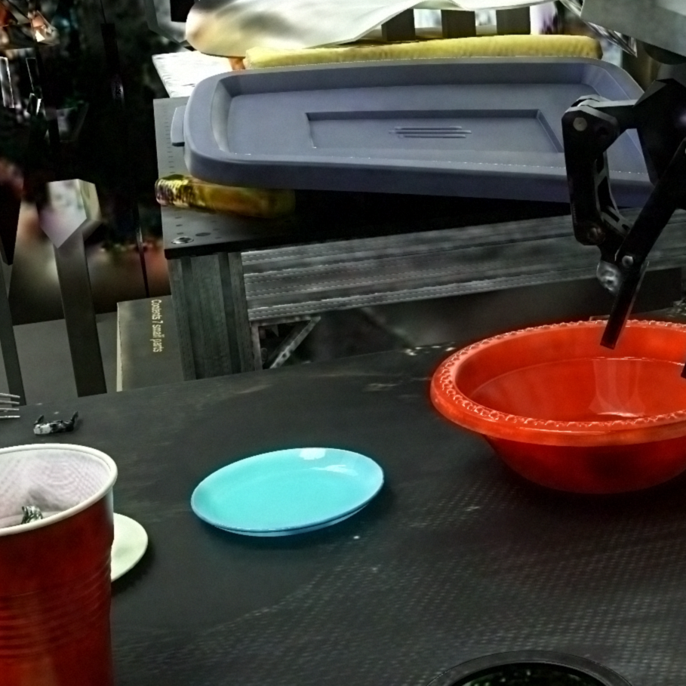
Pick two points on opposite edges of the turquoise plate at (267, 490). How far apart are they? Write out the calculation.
True span ≈ 9.9 cm
Edge pixels: (190, 506), (384, 478)
Apparent span = √((384 - 190)² + (506 - 478)²) = 196 px
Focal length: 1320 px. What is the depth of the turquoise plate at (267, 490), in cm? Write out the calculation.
Distance = focal length × true span / apparent span = 1320 × 9.9 / 196 = 66.7 cm
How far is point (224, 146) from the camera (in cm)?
92.6
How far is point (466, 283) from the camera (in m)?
0.954
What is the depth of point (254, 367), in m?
0.939
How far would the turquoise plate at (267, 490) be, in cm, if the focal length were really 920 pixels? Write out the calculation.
Distance = focal length × true span / apparent span = 920 × 9.9 / 196 = 46.5 cm
